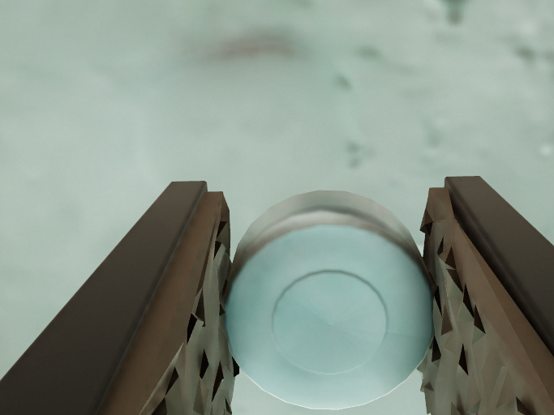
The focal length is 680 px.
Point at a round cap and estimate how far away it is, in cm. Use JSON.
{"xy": [328, 275], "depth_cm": 6.9}
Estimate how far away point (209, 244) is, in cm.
6.4
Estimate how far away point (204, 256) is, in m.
0.061
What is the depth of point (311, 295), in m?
0.070
